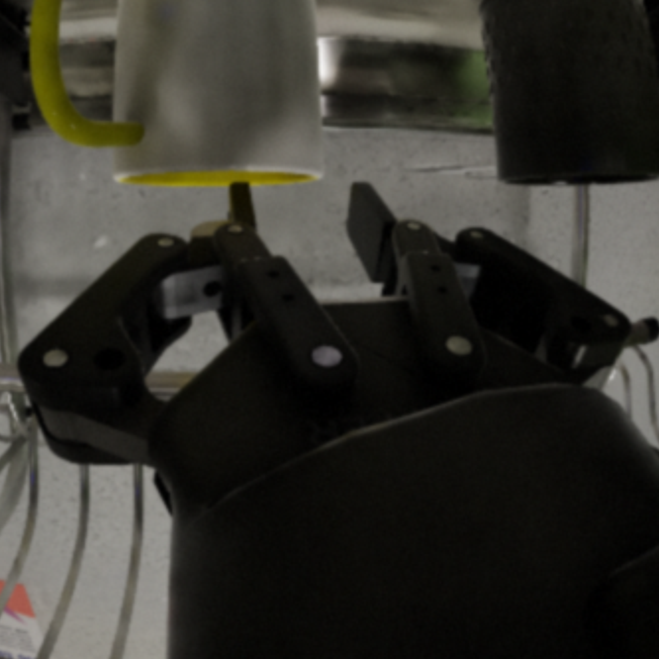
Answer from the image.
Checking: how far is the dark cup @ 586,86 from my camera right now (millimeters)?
162 millimeters
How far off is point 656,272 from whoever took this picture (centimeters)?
51.6 centimeters
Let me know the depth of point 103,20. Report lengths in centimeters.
19.8 centimeters
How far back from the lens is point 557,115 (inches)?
6.8 inches
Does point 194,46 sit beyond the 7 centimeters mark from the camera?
Yep
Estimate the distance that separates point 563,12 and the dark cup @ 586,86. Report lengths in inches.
1.4 inches
